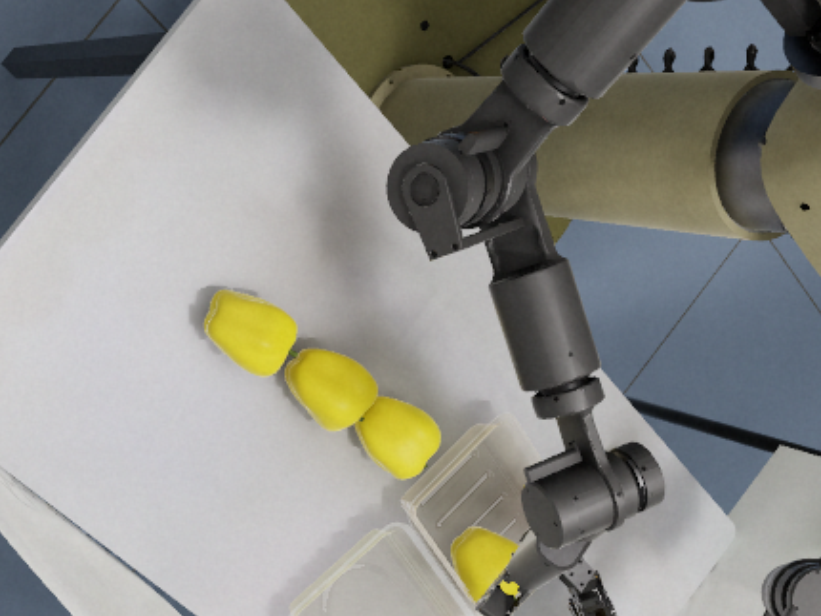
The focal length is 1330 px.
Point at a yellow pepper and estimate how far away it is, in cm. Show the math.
Location: (333, 376)
Opposite edges: (307, 409), (356, 360)
Apparent size = √((356 - 307)² + (409 - 360)²) = 69 px
Real size ≈ 6.8 cm
Depth = focal length × real size / apparent size = 1330 × 6.8 / 69 = 131.1 cm
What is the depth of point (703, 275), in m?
2.53
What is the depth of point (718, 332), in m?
2.58
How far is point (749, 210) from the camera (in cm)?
121.5
